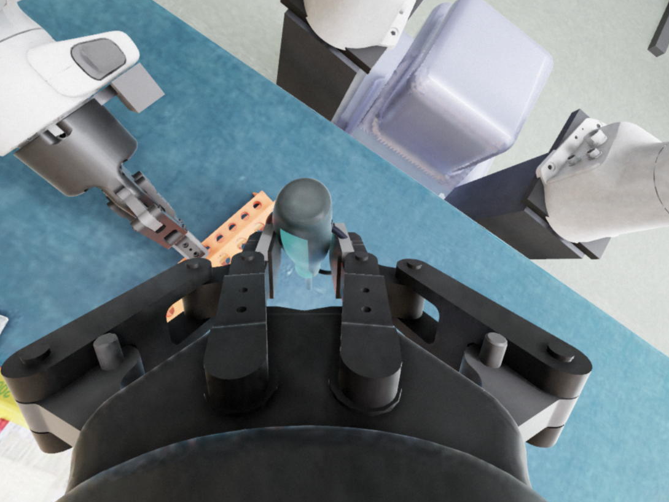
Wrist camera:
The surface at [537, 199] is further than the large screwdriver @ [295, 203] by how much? 41.8 centimeters
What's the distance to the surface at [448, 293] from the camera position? 9.8 centimeters
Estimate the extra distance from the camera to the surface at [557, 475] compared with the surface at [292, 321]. 45.4 centimeters
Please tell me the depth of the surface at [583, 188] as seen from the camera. 48.7 centimeters
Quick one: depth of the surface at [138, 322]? 8.2 centimeters
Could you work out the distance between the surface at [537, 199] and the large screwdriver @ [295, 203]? 54.9 centimeters
